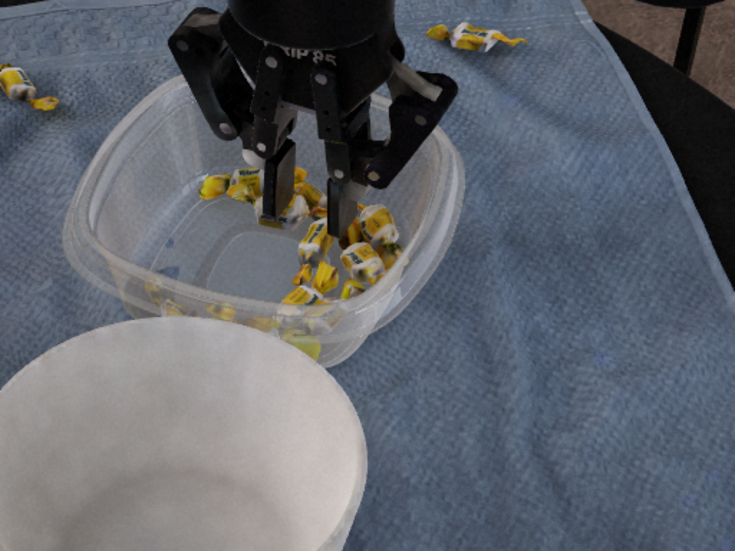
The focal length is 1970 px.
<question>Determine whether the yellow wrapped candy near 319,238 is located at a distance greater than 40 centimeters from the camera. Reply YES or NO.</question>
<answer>YES</answer>
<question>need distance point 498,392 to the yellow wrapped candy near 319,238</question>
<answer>12.4 centimeters or so.</answer>
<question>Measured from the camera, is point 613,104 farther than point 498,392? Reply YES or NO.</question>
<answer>YES</answer>
